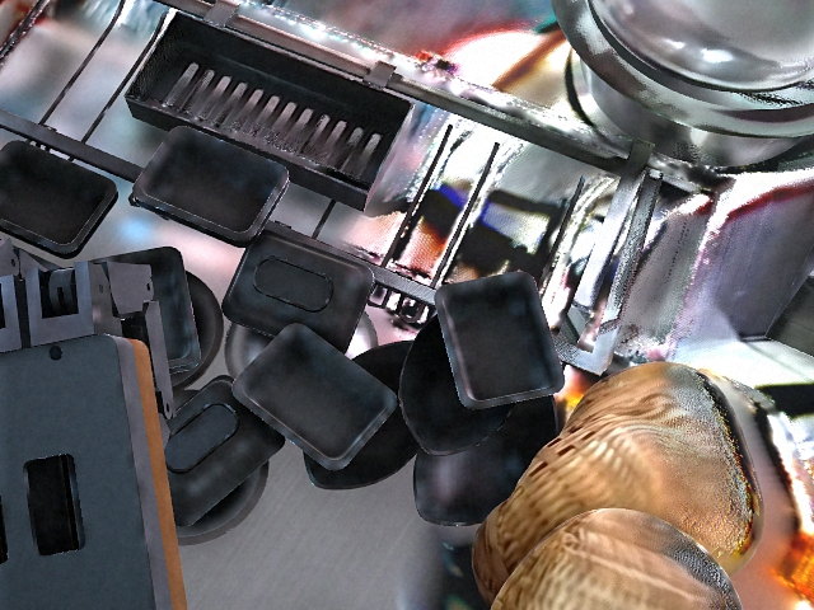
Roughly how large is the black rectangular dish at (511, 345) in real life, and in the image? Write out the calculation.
True size ≈ 6.8 cm
Edge pixels: (447, 352), (549, 326)
Size in pixels = √((549 - 447)² + (352 - 326)²) = 105 px
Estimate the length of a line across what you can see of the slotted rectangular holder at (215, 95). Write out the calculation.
True size ≈ 20.9 cm
Edge pixels: (154, 46), (399, 147)
Size in pixels = √((399 - 154)² + (147 - 46)²) = 265 px
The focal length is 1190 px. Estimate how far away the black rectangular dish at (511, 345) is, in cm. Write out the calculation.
Distance = focal length · true size / size in pixels = 1190 · 6.8 / 105 = 77.1 cm
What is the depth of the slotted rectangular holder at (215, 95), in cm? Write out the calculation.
Distance = focal length · true size / size in pixels = 1190 · 20.9 / 265 = 93.9 cm
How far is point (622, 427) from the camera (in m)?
0.75
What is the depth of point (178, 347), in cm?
80.5
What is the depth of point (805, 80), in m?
0.86
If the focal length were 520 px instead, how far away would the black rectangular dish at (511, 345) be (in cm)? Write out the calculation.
Distance = focal length · true size / size in pixels = 520 · 6.8 / 105 = 33.7 cm
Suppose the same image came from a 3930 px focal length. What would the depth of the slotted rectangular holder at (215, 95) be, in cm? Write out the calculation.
Distance = focal length · true size / size in pixels = 3930 · 20.9 / 265 = 310.0 cm
